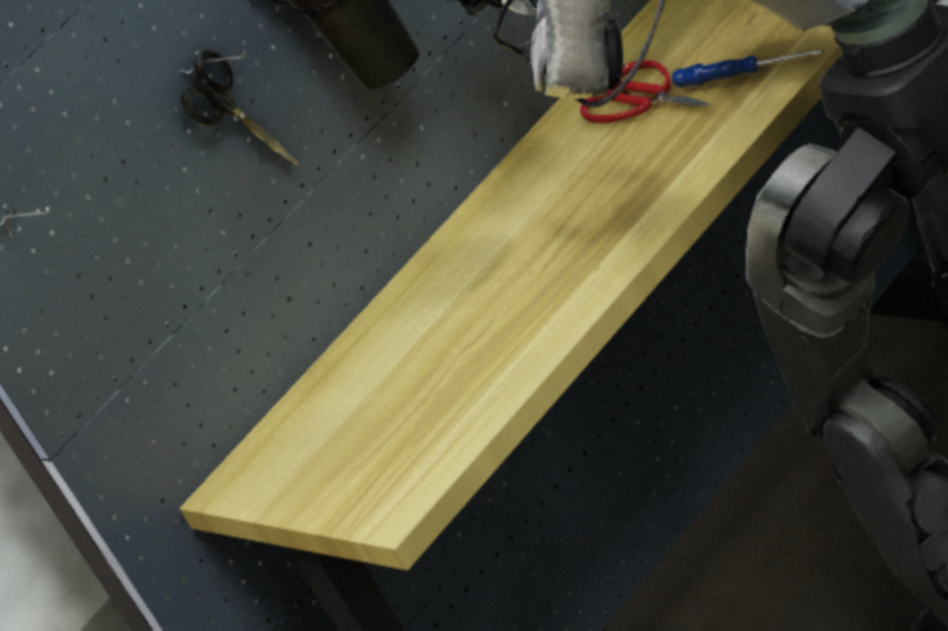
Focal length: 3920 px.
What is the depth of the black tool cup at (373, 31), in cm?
355.4
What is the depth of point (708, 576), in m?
4.169
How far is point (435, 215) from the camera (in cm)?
377.9
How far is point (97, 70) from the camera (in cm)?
350.2
